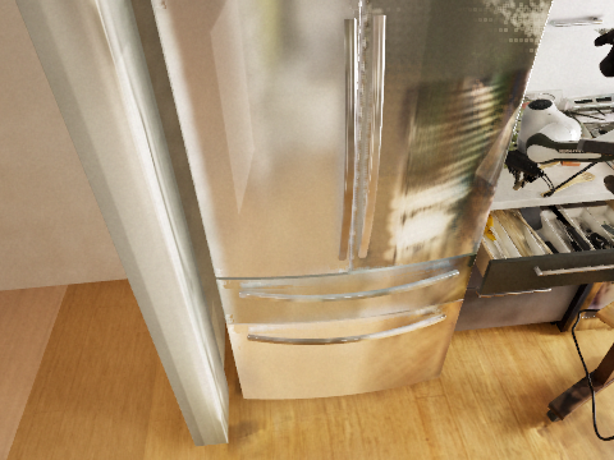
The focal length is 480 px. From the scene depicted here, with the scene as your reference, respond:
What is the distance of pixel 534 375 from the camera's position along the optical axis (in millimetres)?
2260

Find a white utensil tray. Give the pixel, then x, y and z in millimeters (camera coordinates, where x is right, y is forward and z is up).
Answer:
(502, 237), at (755, 1859, -27)

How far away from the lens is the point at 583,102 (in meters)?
2.24

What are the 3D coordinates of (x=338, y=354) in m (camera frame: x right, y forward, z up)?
(0.127, 1.931, -0.505)

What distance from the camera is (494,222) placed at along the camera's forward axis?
6.274ft

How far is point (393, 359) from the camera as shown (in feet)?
6.61

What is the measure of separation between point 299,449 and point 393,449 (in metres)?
0.39

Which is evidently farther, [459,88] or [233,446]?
[233,446]

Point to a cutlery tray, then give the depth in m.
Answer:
[599,214], 1.962 m

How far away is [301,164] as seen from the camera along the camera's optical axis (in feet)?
4.25

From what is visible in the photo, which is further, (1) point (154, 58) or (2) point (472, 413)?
(2) point (472, 413)

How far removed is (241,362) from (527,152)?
1319 mm

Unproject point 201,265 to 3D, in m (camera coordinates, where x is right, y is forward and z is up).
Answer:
(-0.424, 1.902, -0.141)

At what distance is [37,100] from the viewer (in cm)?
199.8

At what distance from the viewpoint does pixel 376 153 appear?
3.945 ft

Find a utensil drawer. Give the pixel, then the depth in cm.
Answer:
(508, 274), 167.7 cm

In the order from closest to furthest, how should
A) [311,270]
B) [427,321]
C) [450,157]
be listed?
[450,157]
[311,270]
[427,321]

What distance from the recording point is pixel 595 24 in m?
1.72

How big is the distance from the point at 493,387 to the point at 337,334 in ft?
2.94

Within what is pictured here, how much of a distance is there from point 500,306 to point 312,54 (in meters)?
1.67
